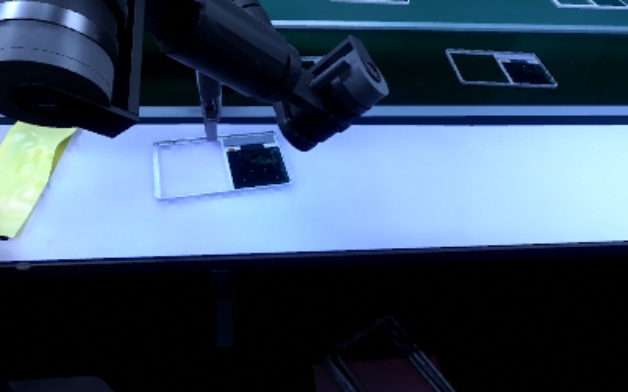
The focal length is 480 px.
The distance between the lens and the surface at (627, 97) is 1355 mm.
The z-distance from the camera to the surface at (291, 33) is 1420 mm.
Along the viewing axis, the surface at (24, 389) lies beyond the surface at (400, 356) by 241 mm.
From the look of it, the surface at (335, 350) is 1038 mm from the camera.
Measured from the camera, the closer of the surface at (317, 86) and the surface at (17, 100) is the surface at (17, 100).
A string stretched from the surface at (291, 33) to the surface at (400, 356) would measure 941 mm.
